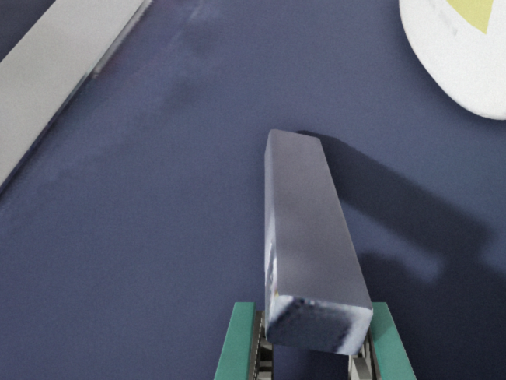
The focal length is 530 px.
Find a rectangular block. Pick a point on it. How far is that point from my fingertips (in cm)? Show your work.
Where the fingertips would meet: pixel (309, 355), depth ≈ 10.8 cm
Rectangular block: pixel (313, 268), depth ≈ 9.0 cm
Ahead = object depth − fingertip depth = 9.0 − 10.8 = -1.8 cm
Right of the fingertips ≈ 0.0 cm
Down from the fingertips ≈ -1.9 cm
Total distance = √(ahead² + right² + down²) = √((-1.8)² + 0.0² + (-1.9)²) = 2.6 cm
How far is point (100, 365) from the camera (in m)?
0.135
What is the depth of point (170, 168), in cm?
16.8
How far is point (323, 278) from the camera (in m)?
0.087
